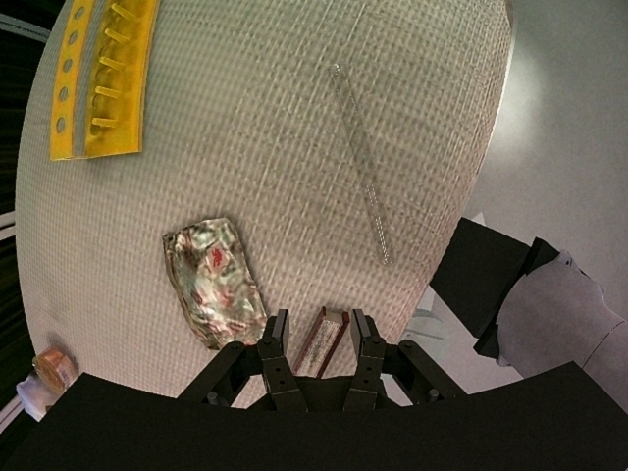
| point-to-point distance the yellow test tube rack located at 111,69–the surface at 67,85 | 0.065m. |
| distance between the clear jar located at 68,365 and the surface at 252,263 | 0.422m. |
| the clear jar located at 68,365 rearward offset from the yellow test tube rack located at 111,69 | 0.094m. |
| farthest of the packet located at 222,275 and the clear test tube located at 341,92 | The packet. |
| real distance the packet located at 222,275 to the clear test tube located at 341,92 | 0.204m. |
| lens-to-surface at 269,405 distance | 0.103m. |
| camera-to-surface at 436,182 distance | 0.256m. |
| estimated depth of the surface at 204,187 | 0.258m. |
